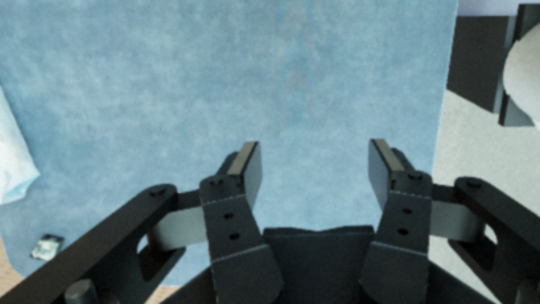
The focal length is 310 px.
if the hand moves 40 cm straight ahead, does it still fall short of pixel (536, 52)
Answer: Nope.
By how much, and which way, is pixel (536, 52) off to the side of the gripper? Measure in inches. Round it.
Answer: Right: 11 in.
